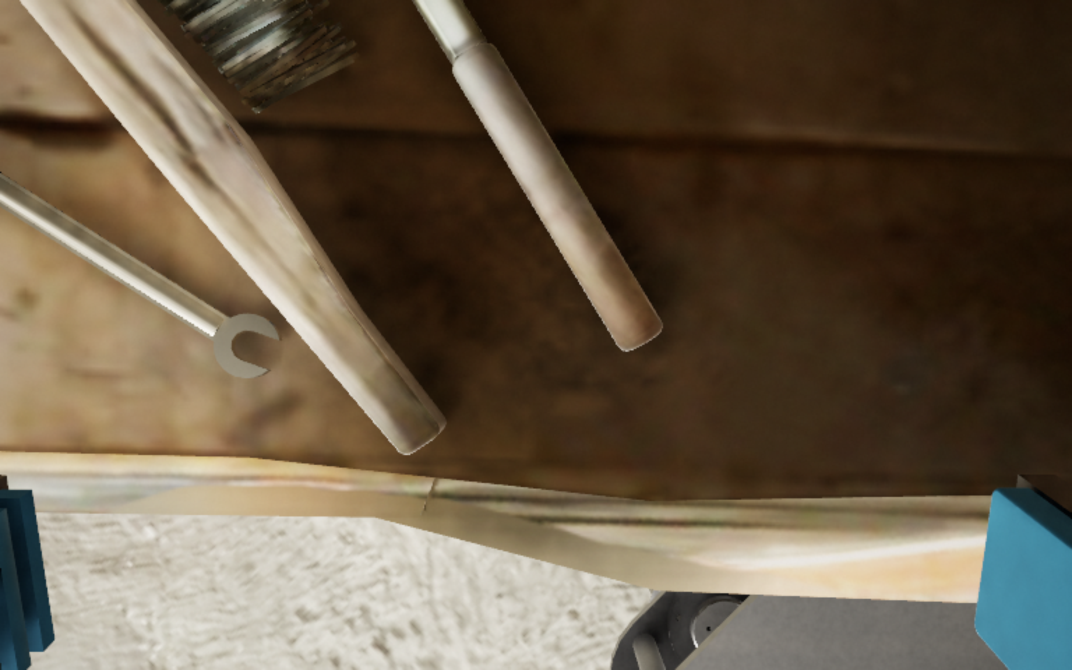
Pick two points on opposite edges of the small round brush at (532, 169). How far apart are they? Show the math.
Actual size ≈ 1.6 cm
Endpoints: (516, 179), (559, 153)
Size in pixels = √((559 − 516)² + (179 − 153)²) = 50 px
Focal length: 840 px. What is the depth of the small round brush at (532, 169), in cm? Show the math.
Depth = focal length × actual size ÷ size in pixels = 840 × 1.6 ÷ 50 = 26.9 cm
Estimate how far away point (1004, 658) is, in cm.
7.9
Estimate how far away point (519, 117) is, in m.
0.261
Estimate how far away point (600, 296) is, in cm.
26.4
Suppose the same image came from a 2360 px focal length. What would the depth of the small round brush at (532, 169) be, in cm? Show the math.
Depth = focal length × actual size ÷ size in pixels = 2360 × 1.6 ÷ 50 = 75.5 cm
